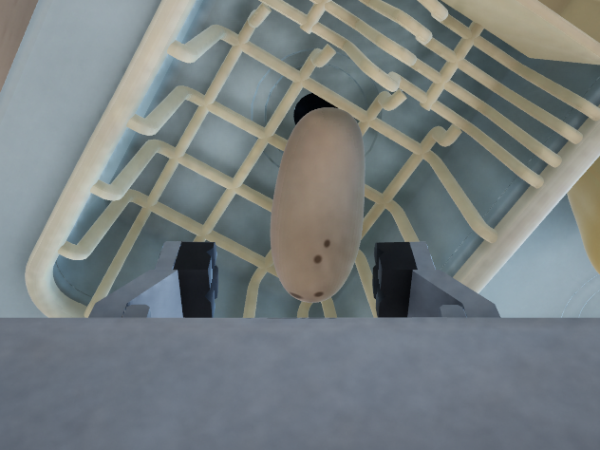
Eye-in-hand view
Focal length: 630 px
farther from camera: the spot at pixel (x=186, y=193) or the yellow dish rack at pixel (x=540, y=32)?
The spot at pixel (x=186, y=193).
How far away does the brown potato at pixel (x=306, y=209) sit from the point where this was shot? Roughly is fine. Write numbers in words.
Twenty-two centimetres.
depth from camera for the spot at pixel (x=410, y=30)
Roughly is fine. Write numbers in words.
Eighteen centimetres.
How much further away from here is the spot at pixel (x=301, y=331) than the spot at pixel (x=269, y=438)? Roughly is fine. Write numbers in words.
Two centimetres.
